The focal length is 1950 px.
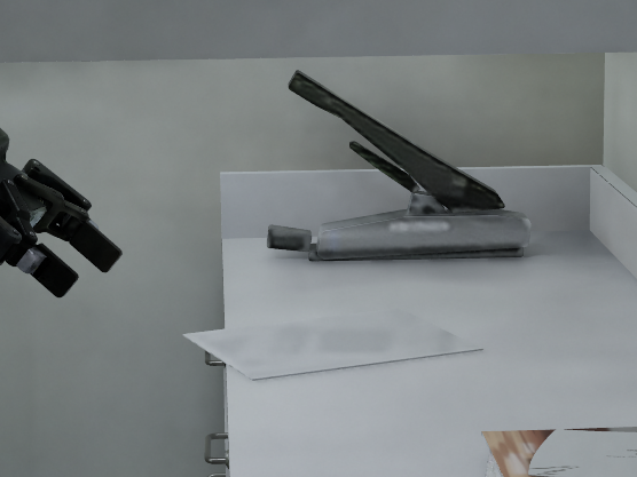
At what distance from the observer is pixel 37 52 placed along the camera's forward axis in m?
1.184

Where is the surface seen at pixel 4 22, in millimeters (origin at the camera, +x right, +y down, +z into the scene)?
(-187, -129, 1179)

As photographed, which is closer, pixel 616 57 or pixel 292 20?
pixel 292 20

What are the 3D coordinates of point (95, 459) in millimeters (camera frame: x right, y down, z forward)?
(-353, 351, 3135)

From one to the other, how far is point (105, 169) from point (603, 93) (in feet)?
2.578

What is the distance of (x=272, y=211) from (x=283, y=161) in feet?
0.259

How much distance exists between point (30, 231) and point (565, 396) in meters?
0.906

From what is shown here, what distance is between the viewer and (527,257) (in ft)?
9.464

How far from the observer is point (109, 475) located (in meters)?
3.141

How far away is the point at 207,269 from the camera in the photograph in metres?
3.083

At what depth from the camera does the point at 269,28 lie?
1.188 meters

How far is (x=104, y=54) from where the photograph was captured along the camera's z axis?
3.892 ft

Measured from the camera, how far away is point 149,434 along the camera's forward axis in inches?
123.28

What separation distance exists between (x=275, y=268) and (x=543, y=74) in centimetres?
55.4

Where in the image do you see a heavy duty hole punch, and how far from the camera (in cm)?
[441, 230], 287.3 cm

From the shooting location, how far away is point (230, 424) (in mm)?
2080

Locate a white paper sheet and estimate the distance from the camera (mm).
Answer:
[325, 344], 2391 mm
